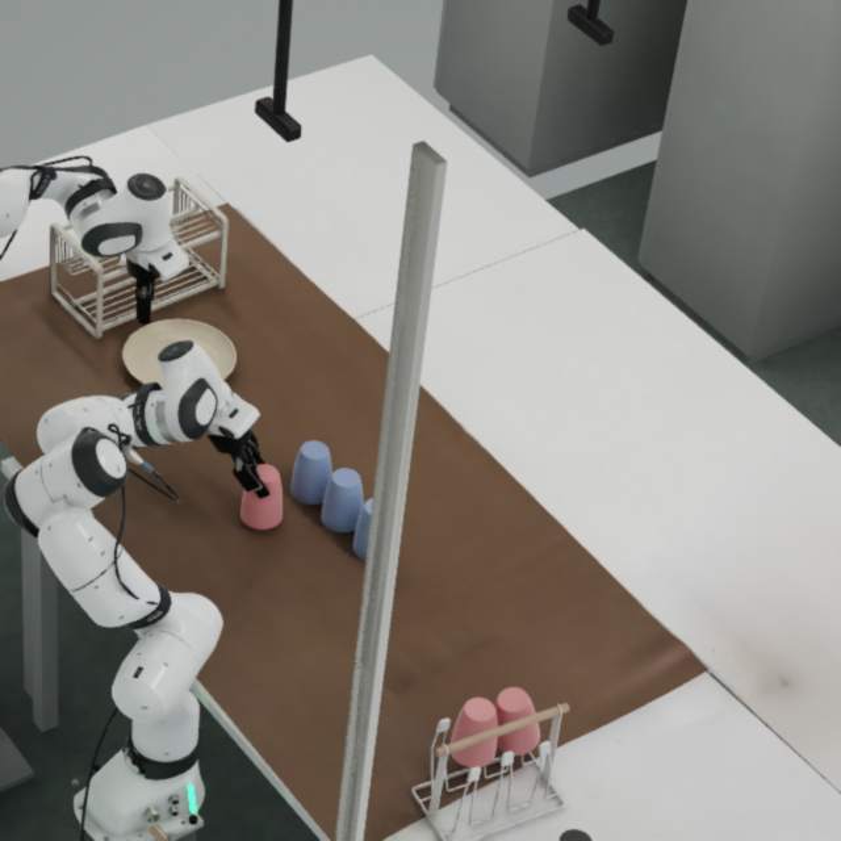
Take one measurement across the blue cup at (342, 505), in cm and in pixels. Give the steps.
Real span: about 12.1 cm
Endpoints: (337, 531), (350, 469)
Apparent span = sqrt((350 - 337)^2 + (531 - 469)^2) = 63 px
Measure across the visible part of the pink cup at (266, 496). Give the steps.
Real span: about 7.2 cm
Endpoints: (243, 496), (282, 496)
Apparent span = 282 - 243 = 39 px
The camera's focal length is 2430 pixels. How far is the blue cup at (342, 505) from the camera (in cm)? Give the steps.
Distance from the camera = focal length * real span / apparent span = 2430 * 12.1 / 63 = 466.7 cm
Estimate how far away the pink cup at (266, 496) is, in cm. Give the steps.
Distance from the camera = focal length * real span / apparent span = 2430 * 7.2 / 39 = 448.6 cm
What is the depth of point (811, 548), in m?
4.62
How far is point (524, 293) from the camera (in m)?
5.12
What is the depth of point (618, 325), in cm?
507.2
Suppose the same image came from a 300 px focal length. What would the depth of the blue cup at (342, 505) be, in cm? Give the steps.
Distance from the camera = focal length * real span / apparent span = 300 * 12.1 / 63 = 57.6 cm
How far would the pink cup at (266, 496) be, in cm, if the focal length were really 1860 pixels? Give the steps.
Distance from the camera = focal length * real span / apparent span = 1860 * 7.2 / 39 = 343.4 cm
